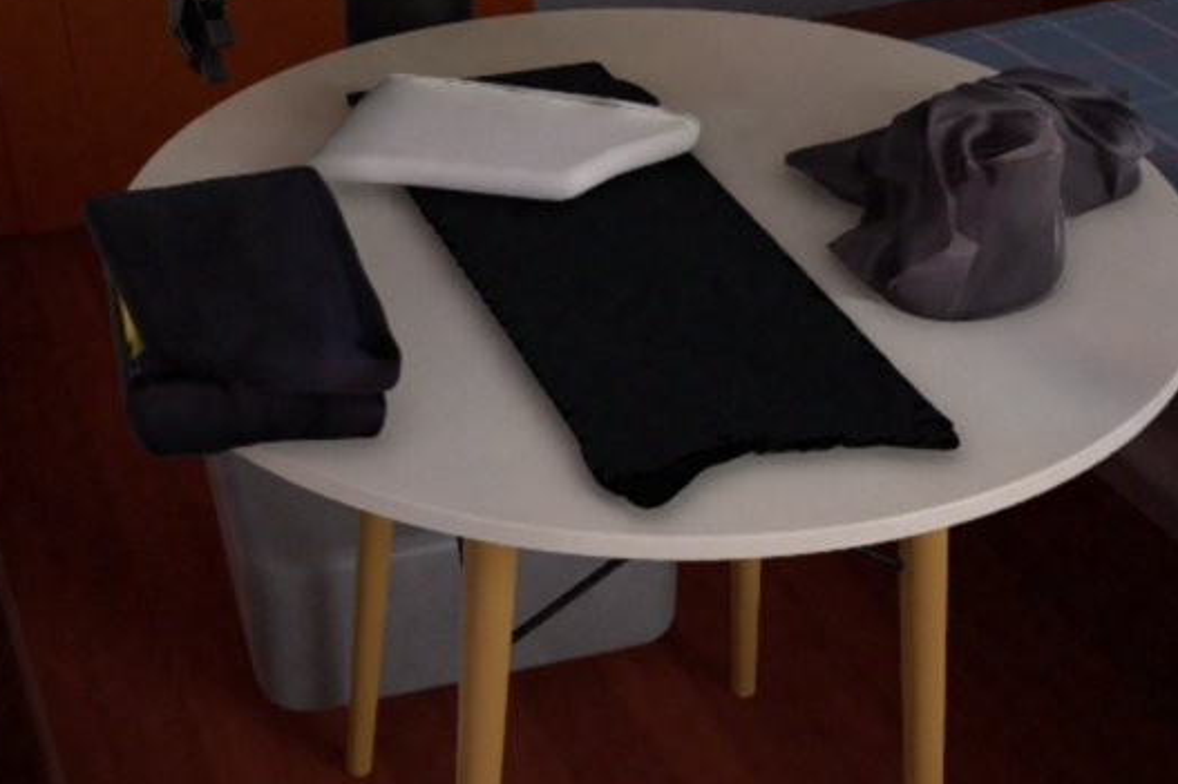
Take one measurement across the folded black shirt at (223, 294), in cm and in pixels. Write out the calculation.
Physical size: about 15.3 cm
Edge pixels: (125, 309), (366, 274)
Size in pixels = sqrt((366 - 125)^2 + (309 - 274)^2) = 244 px
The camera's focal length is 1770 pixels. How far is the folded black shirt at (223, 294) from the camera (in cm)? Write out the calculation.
Distance from the camera = focal length * physical size / size in pixels = 1770 * 15.3 / 244 = 111.0 cm
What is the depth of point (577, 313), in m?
1.20
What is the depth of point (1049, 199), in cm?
119.8
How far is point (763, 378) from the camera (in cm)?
112.7
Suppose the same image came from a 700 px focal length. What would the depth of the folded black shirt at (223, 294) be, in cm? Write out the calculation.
Distance from the camera = focal length * physical size / size in pixels = 700 * 15.3 / 244 = 43.9 cm
